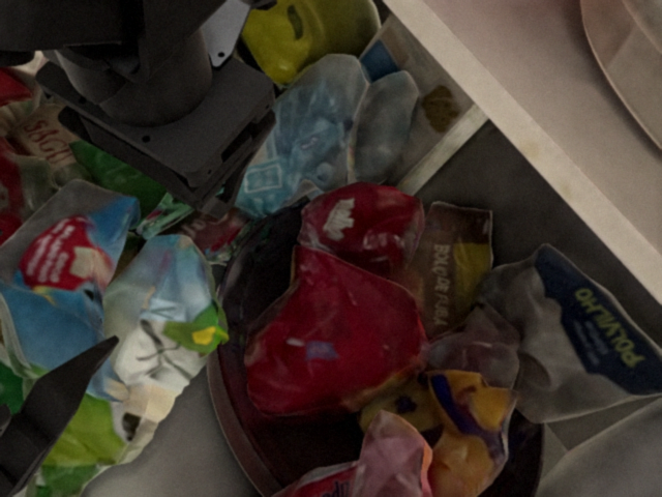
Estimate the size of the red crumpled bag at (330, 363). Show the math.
True size ≈ 11.8 cm
Edges: (307, 416), (370, 273)
Size in pixels = √((370 - 307)² + (416 - 273)²) = 156 px
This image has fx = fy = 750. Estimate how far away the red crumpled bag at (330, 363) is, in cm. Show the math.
Distance from the camera = focal length · true size / size in pixels = 750 · 11.8 / 156 = 56.7 cm
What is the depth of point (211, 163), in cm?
34.4
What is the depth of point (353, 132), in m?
0.629
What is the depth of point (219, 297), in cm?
55.7
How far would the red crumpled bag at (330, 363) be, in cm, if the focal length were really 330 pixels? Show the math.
Distance from the camera = focal length · true size / size in pixels = 330 · 11.8 / 156 = 25.0 cm
